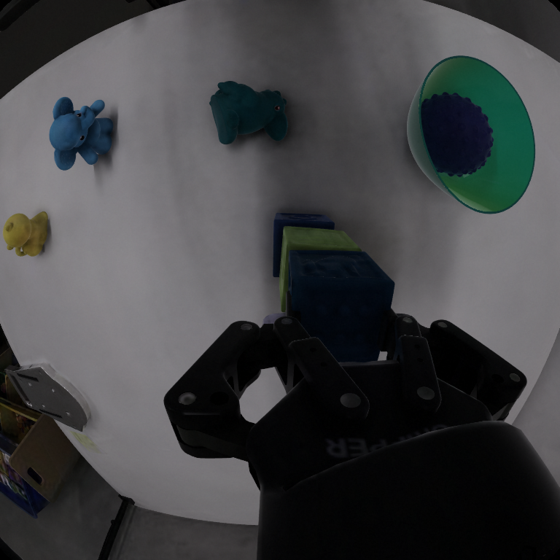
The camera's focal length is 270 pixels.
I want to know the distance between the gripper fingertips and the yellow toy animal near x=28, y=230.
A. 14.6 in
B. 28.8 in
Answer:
A
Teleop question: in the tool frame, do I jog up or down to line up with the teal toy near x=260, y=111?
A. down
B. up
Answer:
B
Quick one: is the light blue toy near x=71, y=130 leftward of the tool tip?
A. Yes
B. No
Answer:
A
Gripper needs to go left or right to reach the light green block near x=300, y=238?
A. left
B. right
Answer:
A
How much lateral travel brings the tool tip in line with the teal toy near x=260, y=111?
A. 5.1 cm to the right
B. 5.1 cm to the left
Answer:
B
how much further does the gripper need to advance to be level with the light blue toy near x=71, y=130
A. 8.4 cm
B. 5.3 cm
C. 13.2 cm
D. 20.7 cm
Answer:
B
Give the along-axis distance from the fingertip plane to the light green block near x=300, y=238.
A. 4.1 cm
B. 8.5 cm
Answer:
A
